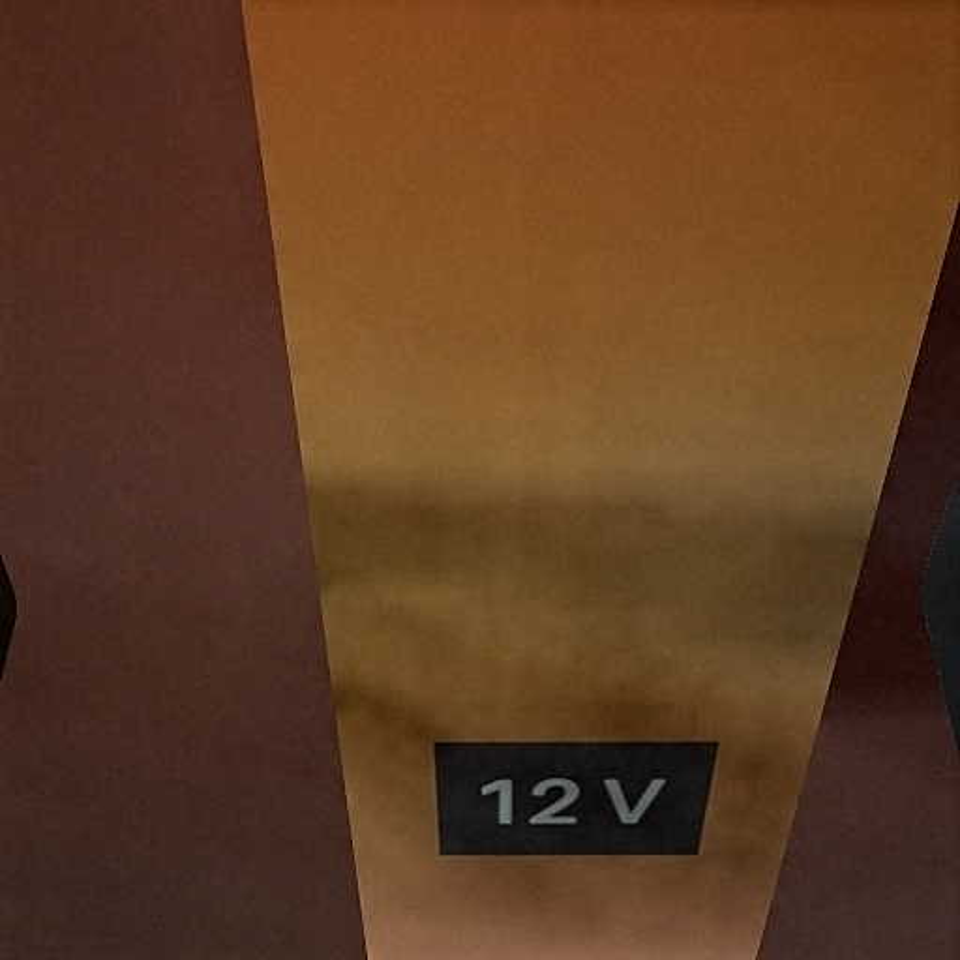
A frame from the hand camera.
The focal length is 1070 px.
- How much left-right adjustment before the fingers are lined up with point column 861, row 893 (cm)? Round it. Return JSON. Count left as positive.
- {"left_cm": -11}
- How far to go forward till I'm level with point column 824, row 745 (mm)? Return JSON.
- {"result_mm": 107}
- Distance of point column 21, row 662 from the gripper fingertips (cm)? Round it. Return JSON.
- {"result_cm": 20}
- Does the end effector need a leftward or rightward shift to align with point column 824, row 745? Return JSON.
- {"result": "right"}
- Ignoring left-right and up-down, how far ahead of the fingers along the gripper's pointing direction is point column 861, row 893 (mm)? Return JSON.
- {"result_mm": 107}
